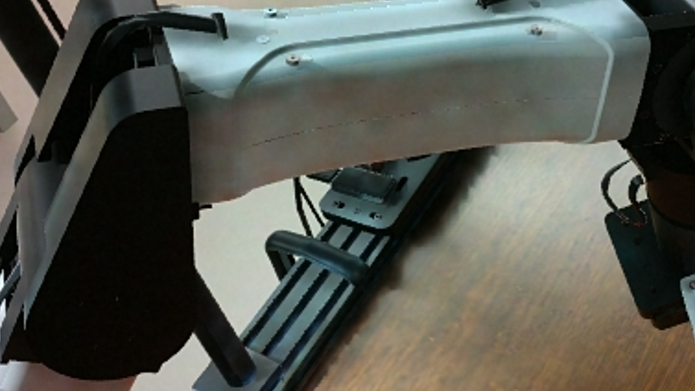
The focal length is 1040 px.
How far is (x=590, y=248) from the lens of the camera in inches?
30.23

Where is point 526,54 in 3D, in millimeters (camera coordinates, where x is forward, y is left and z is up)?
(383, -67, 53)

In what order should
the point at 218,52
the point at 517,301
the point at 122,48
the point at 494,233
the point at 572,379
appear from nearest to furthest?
the point at 218,52
the point at 122,48
the point at 572,379
the point at 517,301
the point at 494,233

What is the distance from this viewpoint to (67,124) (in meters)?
0.418

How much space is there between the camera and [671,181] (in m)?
0.468

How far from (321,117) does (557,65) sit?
0.092 m

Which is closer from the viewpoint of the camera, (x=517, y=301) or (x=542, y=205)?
(x=517, y=301)

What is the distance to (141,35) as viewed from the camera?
1.274ft

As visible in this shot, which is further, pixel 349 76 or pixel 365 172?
pixel 365 172

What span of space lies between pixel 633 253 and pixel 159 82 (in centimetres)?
31.6

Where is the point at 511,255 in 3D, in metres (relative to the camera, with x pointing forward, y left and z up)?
(0.783, -0.124, -0.045)

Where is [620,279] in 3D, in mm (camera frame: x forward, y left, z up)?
(741, -197, -60)

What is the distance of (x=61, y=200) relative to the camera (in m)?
0.363

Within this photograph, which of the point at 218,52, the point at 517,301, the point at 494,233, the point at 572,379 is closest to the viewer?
the point at 218,52

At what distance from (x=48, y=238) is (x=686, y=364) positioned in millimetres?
464

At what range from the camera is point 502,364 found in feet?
2.358

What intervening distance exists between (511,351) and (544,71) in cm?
37.2

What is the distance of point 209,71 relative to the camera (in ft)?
1.160

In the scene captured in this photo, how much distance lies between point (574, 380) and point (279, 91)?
41.1 centimetres

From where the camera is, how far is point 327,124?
0.377 m

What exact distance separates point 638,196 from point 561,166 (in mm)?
71

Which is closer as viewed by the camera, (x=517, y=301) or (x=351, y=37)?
(x=351, y=37)

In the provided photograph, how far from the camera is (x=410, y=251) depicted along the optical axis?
812 millimetres
